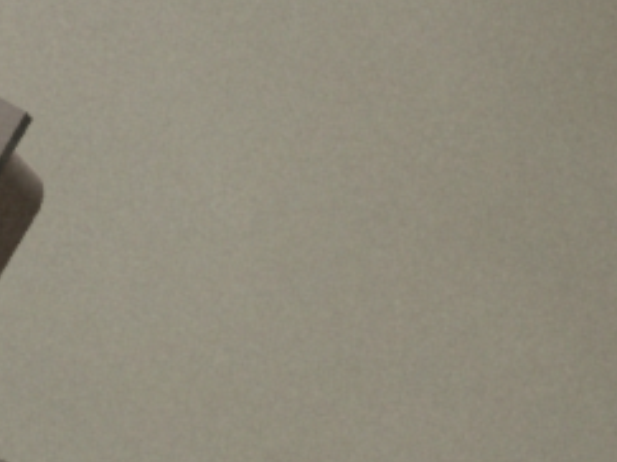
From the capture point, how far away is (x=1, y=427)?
3.560 ft

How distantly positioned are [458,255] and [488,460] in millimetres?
60

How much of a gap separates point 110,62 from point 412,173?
0.300 ft

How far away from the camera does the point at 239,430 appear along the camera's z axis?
108.6 cm

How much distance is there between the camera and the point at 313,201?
3.640 feet

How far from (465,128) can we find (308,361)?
82 mm

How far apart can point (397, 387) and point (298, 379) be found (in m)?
0.027

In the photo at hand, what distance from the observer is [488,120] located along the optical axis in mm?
1119

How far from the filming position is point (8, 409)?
3.566 ft

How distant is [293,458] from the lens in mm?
1083

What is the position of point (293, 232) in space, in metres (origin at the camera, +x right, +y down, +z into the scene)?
(-0.004, 0.000, 1.106)

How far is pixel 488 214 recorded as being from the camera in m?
1.109

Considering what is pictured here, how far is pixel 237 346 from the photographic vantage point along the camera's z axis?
1094 mm

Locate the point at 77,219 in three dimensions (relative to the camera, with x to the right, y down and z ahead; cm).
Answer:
(-6.4, -0.3, 110.7)

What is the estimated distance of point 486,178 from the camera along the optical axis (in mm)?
1112

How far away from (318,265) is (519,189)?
0.198 ft

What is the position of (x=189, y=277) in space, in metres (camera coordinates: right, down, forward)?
(-0.033, 0.013, 1.101)
